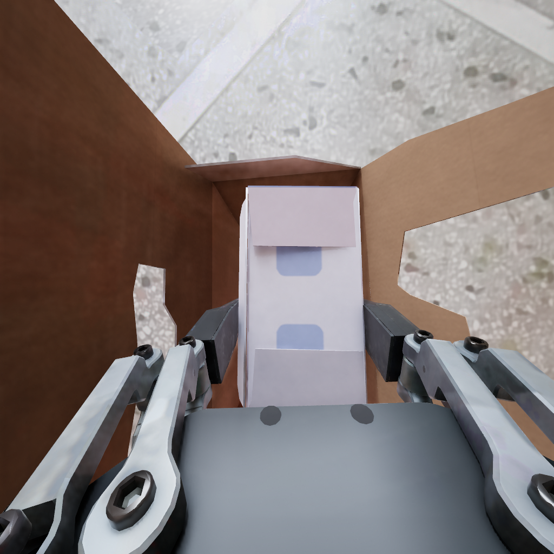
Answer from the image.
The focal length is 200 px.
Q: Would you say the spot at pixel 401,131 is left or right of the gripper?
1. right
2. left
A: 1
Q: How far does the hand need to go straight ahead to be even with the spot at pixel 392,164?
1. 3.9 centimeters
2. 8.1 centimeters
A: 2
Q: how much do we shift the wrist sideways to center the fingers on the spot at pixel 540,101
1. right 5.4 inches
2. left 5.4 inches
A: 1
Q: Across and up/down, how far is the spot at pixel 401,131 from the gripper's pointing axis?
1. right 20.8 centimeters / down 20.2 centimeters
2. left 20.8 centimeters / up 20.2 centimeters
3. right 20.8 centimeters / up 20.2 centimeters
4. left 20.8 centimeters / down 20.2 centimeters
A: 3
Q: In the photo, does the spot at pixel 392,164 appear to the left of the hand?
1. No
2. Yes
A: 1
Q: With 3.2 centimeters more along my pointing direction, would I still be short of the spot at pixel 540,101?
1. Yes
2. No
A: 2
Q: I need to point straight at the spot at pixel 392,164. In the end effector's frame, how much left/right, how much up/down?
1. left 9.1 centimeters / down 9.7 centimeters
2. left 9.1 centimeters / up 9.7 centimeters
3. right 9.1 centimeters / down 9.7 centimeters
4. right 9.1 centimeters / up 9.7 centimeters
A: 4
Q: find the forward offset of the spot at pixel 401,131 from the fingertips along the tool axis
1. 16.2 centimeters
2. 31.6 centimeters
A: 2
